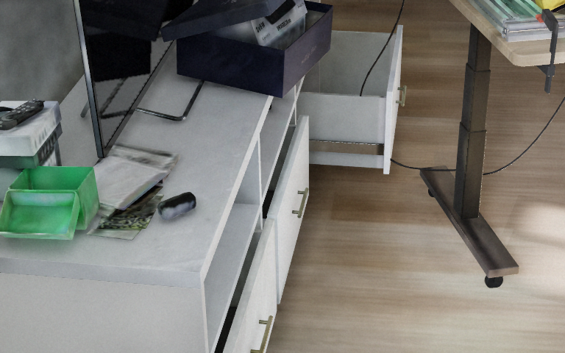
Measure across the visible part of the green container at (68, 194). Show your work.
Actual span ~ 16.9 cm
Edge pixels: (2, 202), (99, 202)
Span in the image = 99 - 2 = 97 px
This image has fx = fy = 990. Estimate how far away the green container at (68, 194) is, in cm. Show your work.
Depth = focal length * actual span / span in the image = 990 * 16.9 / 97 = 172.5 cm
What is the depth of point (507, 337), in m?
2.42
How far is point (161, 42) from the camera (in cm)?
226.8
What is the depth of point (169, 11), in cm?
232.8
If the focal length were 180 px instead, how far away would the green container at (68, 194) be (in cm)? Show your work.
Depth = focal length * actual span / span in the image = 180 * 16.9 / 97 = 31.4 cm
